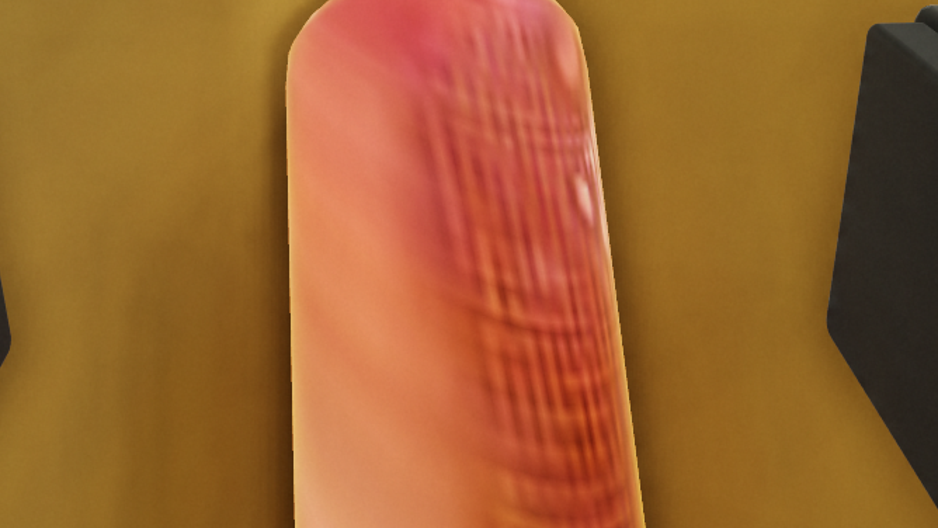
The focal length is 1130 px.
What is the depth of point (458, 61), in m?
0.085
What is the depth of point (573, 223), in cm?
8.4
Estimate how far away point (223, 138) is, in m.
0.111
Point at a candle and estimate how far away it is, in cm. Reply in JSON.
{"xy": [421, 368], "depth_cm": 7.7}
